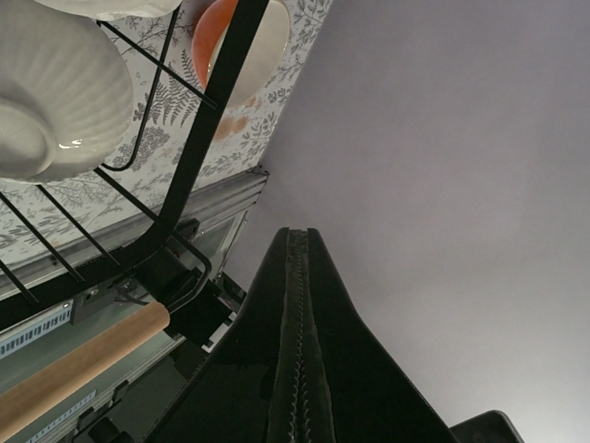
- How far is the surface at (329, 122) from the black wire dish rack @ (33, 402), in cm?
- 60.7 cm
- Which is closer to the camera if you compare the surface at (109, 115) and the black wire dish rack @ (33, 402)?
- the black wire dish rack @ (33, 402)
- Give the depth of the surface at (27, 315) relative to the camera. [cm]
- 20.8 cm
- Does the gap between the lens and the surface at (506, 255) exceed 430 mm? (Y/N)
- Y
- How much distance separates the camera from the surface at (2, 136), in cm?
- 20.1 cm
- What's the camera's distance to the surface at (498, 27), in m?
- 0.532 m
